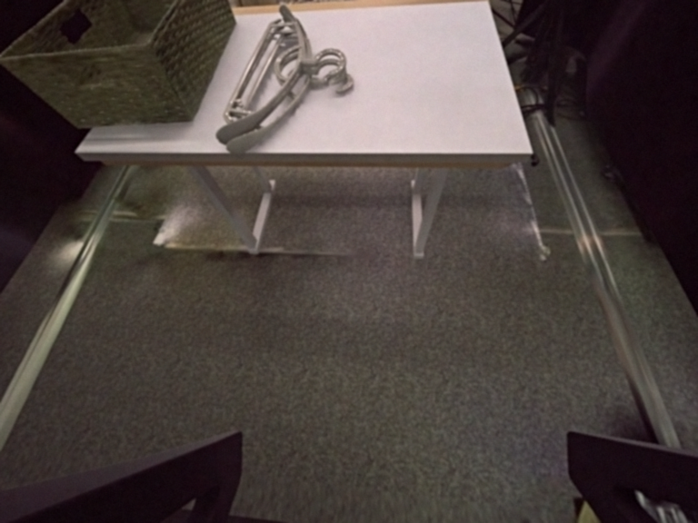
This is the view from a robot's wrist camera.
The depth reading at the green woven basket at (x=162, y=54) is 17.1 inches.
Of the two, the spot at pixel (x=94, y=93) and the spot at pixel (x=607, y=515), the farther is the spot at pixel (x=94, y=93).
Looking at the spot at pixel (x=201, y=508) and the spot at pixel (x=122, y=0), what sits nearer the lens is the spot at pixel (x=201, y=508).
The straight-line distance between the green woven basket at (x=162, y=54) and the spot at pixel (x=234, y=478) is 23.2 inches.
